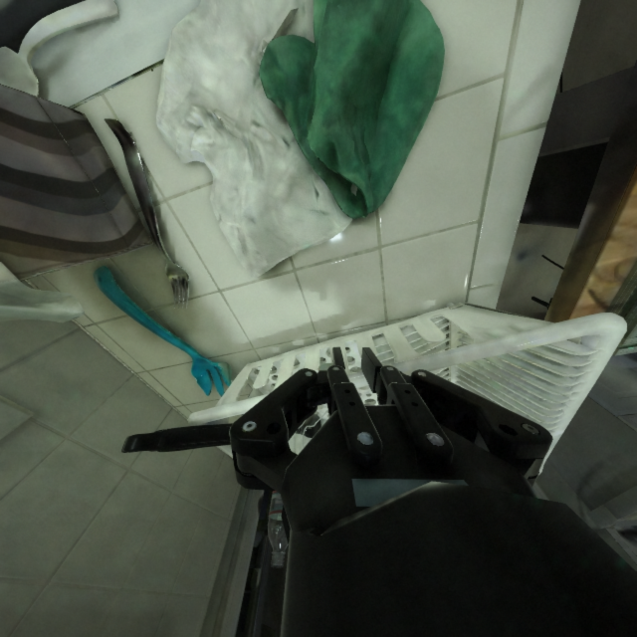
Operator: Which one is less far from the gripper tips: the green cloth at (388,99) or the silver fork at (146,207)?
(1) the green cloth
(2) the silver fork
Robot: (1) the green cloth
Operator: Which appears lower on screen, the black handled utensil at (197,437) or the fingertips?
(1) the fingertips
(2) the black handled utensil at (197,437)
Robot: (2) the black handled utensil at (197,437)
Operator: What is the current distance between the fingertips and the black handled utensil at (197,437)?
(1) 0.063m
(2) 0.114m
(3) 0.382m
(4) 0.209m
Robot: (4) 0.209m
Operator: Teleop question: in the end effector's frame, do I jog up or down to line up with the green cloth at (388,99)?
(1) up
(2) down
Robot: (1) up
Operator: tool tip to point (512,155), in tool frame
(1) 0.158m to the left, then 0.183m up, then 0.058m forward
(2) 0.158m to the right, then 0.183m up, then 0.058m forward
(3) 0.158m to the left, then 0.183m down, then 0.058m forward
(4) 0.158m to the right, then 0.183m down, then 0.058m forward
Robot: (2) 0.158m to the right, then 0.183m up, then 0.058m forward
